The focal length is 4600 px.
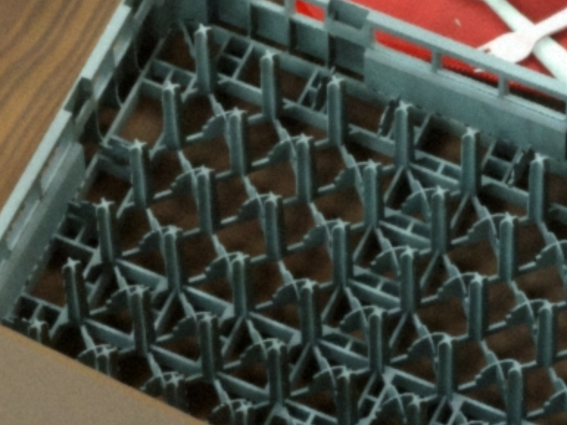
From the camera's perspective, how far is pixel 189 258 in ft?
10.819

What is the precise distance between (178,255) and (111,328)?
7.4cm

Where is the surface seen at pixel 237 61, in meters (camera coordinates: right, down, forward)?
(-0.033, -0.111, 3.357)

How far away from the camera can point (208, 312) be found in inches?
127.44

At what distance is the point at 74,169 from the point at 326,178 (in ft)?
0.611

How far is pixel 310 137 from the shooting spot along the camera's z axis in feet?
10.609

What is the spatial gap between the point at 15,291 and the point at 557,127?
0.402 meters

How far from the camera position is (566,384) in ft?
10.623

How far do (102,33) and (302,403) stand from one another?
0.343 m

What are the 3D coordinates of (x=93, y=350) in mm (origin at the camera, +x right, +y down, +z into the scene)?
(-133, 97, 3222)

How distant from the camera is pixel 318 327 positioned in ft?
10.595

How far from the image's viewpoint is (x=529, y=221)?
328.8 cm

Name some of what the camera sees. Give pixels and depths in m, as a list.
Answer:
- white fork (520,43): 3.365 m
- gray dishwasher rack (516,130): 3.298 m

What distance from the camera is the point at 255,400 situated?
127.40 inches

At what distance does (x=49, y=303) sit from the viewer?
3.261 meters
